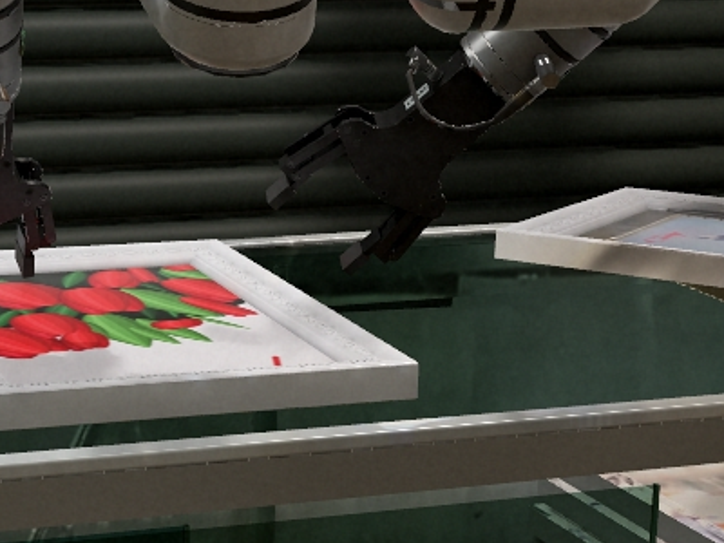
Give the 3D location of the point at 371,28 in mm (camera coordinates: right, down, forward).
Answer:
(14, -359, 3284)

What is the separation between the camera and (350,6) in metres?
3.288

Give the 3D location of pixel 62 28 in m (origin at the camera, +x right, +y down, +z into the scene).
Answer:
(-0.422, -0.343, 3.103)

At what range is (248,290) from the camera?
1.439m

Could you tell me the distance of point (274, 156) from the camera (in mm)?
3281

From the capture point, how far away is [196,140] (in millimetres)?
3212

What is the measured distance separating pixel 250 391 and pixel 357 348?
93 millimetres

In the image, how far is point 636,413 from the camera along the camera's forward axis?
1.235 metres

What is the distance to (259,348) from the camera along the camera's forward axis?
1.315 metres

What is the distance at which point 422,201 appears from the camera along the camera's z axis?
1.365 meters

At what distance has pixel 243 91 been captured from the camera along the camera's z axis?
3.228 m

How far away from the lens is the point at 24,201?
1.255 m

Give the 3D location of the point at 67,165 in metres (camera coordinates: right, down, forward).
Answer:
(-0.422, -0.152, 3.161)
